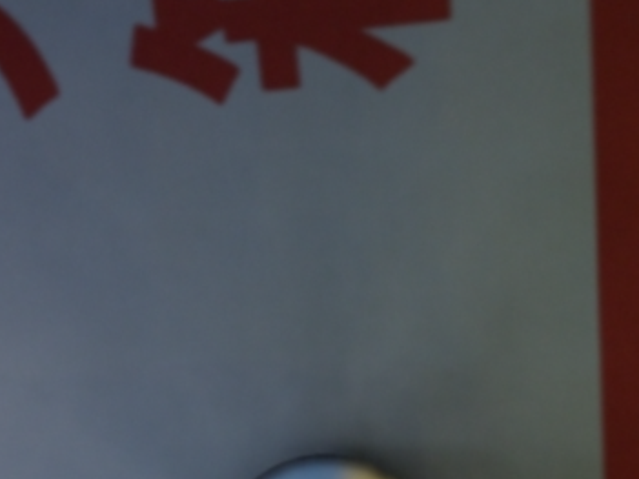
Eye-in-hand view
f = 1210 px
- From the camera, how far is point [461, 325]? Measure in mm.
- About 113 millimeters
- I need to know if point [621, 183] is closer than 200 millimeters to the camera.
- Yes
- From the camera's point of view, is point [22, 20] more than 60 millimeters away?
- Yes
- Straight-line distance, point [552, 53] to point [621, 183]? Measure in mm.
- About 13 millimeters
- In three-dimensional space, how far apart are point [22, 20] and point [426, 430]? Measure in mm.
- About 53 millimeters
